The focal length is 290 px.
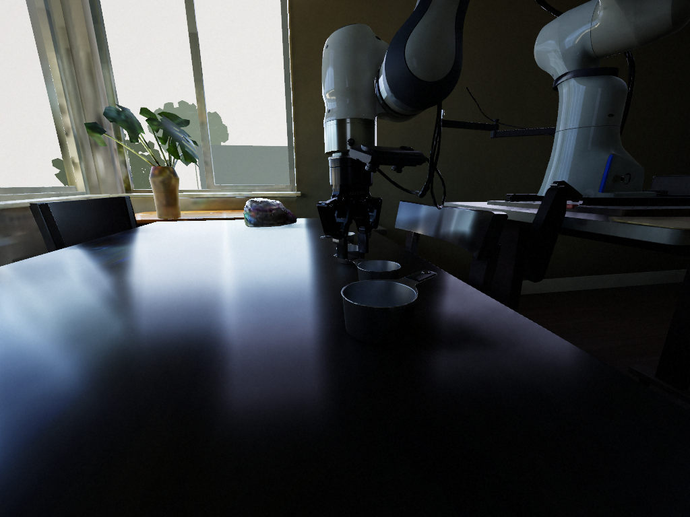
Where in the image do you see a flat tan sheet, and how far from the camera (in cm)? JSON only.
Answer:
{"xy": [679, 221], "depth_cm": 45.0}

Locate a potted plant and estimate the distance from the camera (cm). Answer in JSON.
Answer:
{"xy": [161, 188], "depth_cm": 140.1}

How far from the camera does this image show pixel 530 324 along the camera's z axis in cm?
35.9

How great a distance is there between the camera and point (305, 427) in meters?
0.21

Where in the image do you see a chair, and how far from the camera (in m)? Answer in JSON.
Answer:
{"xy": [418, 217], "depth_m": 0.825}

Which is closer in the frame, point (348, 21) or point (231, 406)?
point (231, 406)

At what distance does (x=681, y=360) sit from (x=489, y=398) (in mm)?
1626

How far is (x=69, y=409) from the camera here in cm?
22.5

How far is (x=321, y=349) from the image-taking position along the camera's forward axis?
1.004 ft

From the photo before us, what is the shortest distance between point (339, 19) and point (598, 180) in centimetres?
182.7

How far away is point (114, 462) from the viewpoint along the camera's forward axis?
182 millimetres

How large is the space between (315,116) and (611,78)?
62.51 inches

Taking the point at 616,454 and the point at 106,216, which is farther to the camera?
the point at 106,216

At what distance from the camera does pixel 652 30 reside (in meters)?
0.51

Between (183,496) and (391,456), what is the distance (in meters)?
0.12

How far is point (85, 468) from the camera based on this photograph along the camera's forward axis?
178mm

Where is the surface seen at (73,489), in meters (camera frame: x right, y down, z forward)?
(-0.155, 0.132, 0.166)

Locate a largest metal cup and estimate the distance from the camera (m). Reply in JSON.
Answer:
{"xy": [374, 315], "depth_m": 0.300}

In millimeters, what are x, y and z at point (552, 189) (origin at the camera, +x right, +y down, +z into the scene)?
(384, -128, 538)

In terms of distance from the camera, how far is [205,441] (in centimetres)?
19.7
